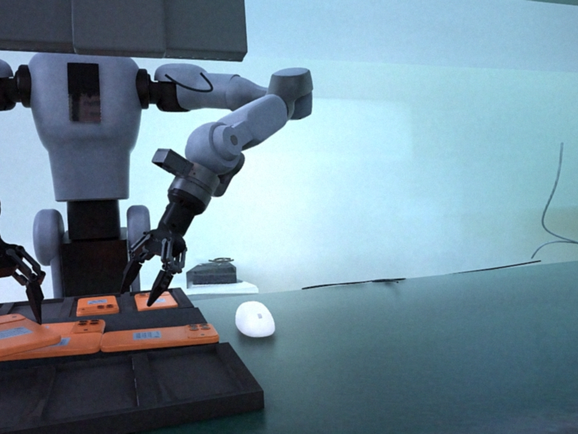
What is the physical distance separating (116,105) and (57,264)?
411 mm

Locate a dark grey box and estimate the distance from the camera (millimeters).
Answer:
[228,273], 2049 millimeters

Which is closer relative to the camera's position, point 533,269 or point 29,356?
point 29,356

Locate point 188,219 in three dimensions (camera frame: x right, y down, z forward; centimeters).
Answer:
(-17.3, 0.4, 81.9)

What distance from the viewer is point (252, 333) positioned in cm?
77.3

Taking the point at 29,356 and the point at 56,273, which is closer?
the point at 29,356

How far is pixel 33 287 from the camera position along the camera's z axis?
0.63m

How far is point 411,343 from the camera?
72.3 cm

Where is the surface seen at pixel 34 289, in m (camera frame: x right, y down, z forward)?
(-0.337, 0.095, 0.631)

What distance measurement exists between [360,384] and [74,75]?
972 millimetres

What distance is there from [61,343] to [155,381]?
0.18 meters

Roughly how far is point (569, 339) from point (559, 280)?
1.676 ft

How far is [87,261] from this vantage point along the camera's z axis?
117.2 cm

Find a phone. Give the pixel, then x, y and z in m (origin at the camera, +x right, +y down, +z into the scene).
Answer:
(153, 342), at (-0.189, 0.173, 0.664)

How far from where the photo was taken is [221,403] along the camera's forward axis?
0.50 metres

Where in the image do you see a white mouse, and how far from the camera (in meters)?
(251, 324), 0.778 meters

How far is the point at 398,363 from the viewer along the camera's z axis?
64.0cm

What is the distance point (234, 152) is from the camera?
83.8 cm

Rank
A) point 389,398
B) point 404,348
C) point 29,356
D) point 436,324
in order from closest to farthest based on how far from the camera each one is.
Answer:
point 389,398 < point 29,356 < point 404,348 < point 436,324

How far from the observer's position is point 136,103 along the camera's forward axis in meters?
1.21
